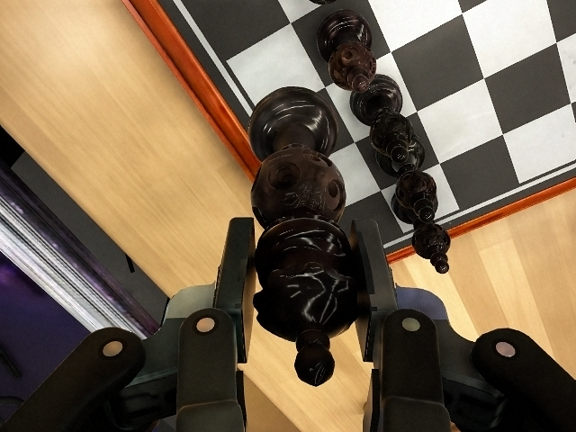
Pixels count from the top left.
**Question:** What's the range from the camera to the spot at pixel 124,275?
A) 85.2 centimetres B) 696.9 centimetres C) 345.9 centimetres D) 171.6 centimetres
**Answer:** D

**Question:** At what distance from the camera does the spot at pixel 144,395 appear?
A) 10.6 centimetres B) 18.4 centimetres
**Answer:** A

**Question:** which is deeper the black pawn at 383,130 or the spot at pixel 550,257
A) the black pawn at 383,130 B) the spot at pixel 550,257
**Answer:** B

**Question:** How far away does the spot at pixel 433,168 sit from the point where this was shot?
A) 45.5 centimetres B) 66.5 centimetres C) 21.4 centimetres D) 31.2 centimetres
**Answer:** D

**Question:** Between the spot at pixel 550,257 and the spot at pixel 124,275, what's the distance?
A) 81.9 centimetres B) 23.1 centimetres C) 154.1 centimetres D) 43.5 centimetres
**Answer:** C

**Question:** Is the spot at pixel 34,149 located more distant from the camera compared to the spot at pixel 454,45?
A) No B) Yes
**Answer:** B

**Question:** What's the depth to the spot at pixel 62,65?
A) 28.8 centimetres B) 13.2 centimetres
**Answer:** A

